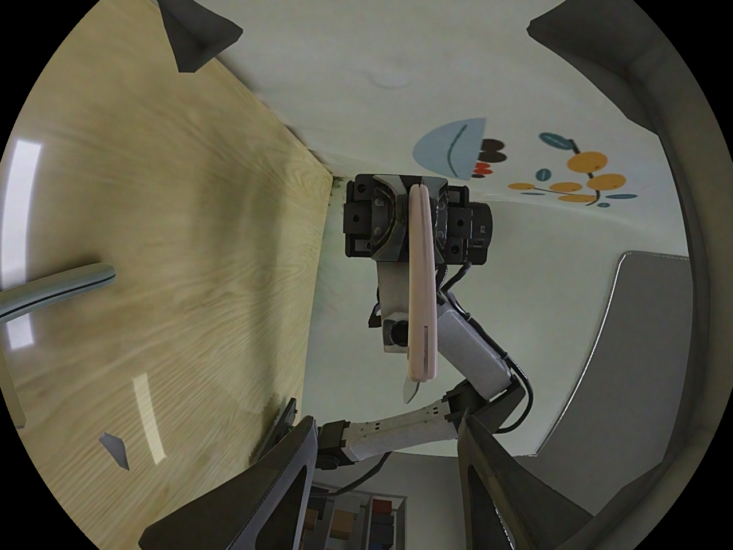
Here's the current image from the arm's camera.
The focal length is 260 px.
[request] Find the real distance, not the image one, between the grey folding knife at (73,282) and the pink folding knife at (420,325). Give it in mm.
[reply] 147 millimeters
[request] The grey folding knife at (73,282) is how far from the camera? Give it in mm.
[reply] 64 millimeters
[request] Give me the difference in range between point (264,164) and the pink folding knife at (420,325), the first being farther. Give it in mm.
[reply] 183 millimeters
[request] camera to point (386,255) distance pls
Give it in mm.
[reply] 177 millimeters
[request] Which is farther out, point (255,218) or point (461,428)?
[reply] point (255,218)
[request] Now find how far point (224,403) is from point (461,428). Give it in mm.
[reply] 284 millimeters
[request] Distance of point (129,259) from the lens? Give it in mm.
[reply] 115 millimeters
